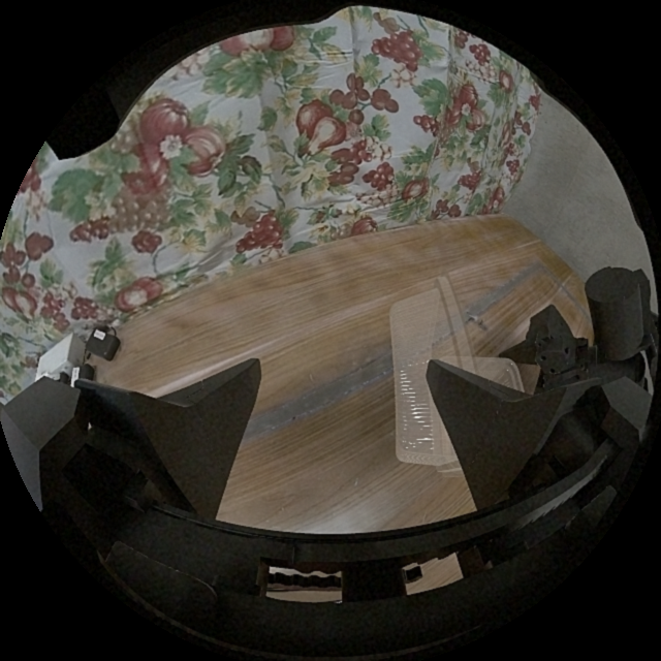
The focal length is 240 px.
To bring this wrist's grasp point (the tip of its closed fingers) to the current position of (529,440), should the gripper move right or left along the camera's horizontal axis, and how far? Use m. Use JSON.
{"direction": "right", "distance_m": 0.048}

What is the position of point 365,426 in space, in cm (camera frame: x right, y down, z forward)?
(3.9, 10.7, 24.8)

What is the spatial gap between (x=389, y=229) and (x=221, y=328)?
1.316ft

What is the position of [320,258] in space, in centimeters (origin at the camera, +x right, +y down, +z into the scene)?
(-1.8, -12.9, 41.2)

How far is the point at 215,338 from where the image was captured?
12.20 inches

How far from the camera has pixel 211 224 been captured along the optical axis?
0.947 feet

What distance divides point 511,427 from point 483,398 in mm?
16

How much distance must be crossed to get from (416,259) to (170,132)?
452mm

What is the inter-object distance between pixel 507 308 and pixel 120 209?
0.645 metres

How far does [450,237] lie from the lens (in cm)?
48.6

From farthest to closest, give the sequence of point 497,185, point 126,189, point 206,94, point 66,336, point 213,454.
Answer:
point 497,185
point 66,336
point 126,189
point 206,94
point 213,454

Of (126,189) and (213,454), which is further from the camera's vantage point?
(126,189)

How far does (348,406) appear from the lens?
26.1 cm

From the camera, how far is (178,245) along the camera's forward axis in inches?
11.36

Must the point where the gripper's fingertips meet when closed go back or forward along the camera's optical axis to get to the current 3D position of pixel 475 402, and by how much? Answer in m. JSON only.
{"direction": "back", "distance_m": 0.039}

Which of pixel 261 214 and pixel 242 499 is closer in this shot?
pixel 242 499

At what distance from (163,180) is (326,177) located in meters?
0.259

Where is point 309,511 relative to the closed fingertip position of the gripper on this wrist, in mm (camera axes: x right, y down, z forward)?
(-29, 166, 82)

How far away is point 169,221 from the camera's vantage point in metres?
0.254

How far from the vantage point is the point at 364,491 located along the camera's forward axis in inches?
8.08

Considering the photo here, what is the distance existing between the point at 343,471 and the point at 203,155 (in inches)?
15.82

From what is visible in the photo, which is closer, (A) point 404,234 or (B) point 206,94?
(B) point 206,94

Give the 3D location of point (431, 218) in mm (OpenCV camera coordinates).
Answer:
(276, -307, 557)

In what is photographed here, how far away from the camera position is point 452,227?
0.517 m

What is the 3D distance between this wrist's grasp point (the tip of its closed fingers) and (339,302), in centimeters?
25.0

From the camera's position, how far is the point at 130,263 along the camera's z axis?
0.866 feet

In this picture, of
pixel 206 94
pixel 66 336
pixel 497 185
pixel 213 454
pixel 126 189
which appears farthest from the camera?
pixel 497 185
